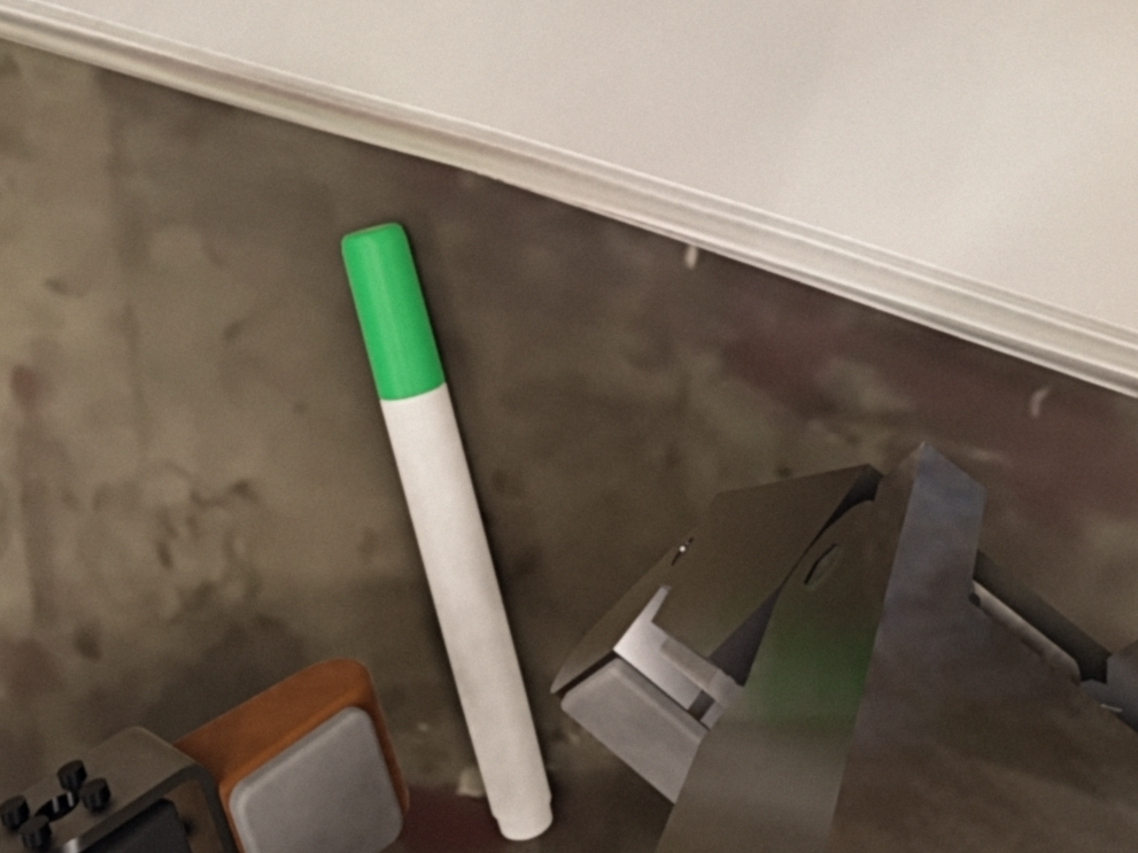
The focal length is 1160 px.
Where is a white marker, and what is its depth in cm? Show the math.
Position in the image: (455, 533)
Edge pixels: (414, 396), (528, 838)
Apparent size = √((528 - 414)² + (838 - 396)²) = 456 px
Actual size ≈ 9.2 cm
Distance from the camera = focal length × actual size / apparent size = 1160 × 9.2 / 456 = 23.4 cm
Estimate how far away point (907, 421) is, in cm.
22.3
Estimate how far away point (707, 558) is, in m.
0.15
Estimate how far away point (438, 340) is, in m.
0.23
